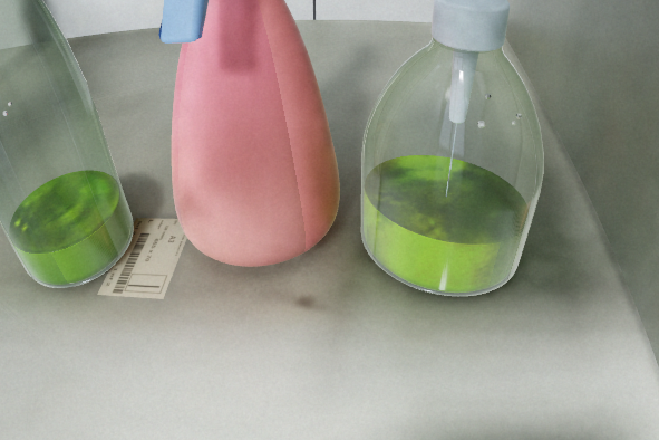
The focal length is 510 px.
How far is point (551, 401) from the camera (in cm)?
20.1
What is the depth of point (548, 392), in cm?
20.4
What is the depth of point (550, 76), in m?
0.374
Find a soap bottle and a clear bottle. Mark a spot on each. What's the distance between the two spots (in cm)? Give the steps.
Soap bottle: pixel (477, 165), depth ~ 19.0 cm
Clear bottle: pixel (64, 195), depth ~ 20.0 cm
Offset in the image plane ~ 18.2 cm
Depth offset = 20.0 - 19.0 = 1.0 cm
Total distance = sqrt(offset in the image plane**2 + depth offset**2) = sqrt(18.2**2 + 1.0**2) = 18.2 cm
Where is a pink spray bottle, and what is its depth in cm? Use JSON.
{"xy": [222, 8], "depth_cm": 17.7}
